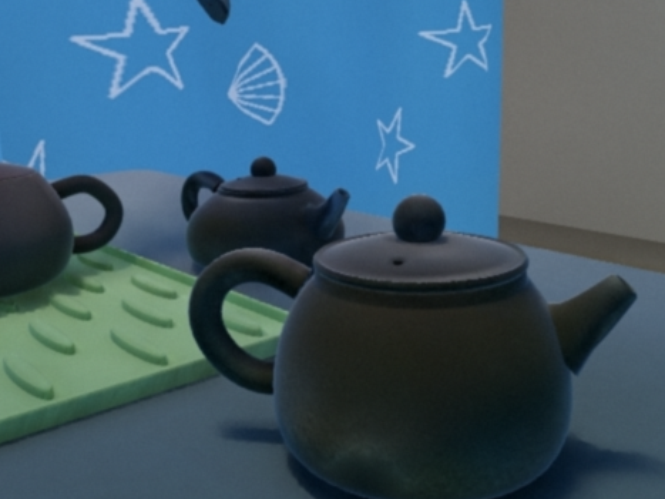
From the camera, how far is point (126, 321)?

30.7 centimeters

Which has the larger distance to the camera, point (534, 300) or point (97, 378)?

point (97, 378)

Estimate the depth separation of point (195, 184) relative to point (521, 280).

23.7 centimeters

